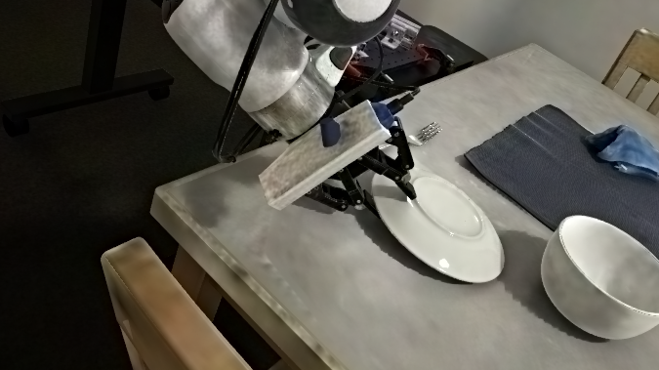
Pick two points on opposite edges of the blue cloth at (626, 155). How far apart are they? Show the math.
Actual span ≈ 8.2 cm
Edge pixels: (617, 170), (641, 135)
Span in pixels = sqrt((641 - 617)^2 + (170 - 135)^2) = 42 px
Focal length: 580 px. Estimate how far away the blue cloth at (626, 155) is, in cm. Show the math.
Depth = focal length * actual span / span in pixels = 580 * 8.2 / 42 = 113.2 cm
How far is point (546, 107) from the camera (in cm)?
119.4
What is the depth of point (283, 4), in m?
0.488
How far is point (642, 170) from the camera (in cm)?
107.0
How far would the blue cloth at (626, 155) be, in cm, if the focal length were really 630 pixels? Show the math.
Depth = focal length * actual span / span in pixels = 630 * 8.2 / 42 = 123.0 cm
